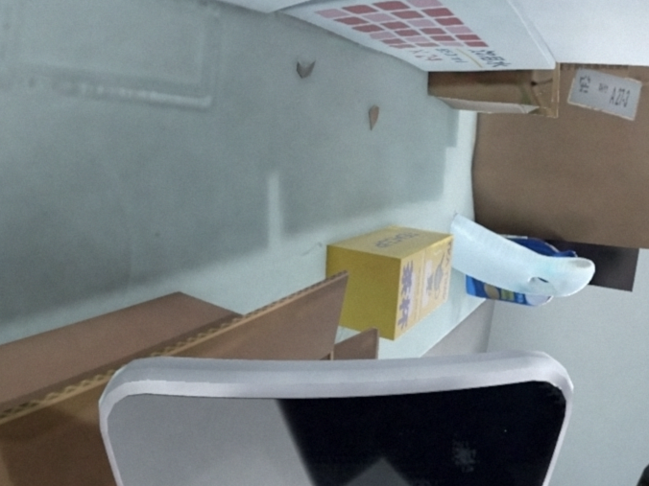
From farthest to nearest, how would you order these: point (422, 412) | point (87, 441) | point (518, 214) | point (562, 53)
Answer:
point (518, 214) → point (562, 53) → point (87, 441) → point (422, 412)

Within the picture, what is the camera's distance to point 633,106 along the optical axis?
0.69 meters

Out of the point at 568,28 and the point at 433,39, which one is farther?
the point at 433,39

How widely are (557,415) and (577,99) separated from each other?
0.85m

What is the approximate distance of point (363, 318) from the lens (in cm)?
48.8

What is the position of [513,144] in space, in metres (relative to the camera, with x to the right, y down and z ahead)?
(0.359, -0.184, 0.832)

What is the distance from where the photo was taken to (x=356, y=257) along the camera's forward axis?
48.0cm

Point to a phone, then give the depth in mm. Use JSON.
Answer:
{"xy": [403, 461], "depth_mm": 69}

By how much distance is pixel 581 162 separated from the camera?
76.2 cm

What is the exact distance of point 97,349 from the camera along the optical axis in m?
0.24

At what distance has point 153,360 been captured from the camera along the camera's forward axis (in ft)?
0.23

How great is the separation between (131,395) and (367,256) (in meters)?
0.41

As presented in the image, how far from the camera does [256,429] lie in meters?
0.07

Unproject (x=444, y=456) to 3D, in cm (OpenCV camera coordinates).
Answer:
(1.9, 3.5, 6.9)

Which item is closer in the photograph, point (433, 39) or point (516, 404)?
point (516, 404)

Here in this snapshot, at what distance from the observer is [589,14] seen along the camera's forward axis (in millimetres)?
323

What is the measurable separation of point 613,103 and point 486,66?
33.6cm

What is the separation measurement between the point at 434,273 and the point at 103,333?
383 millimetres
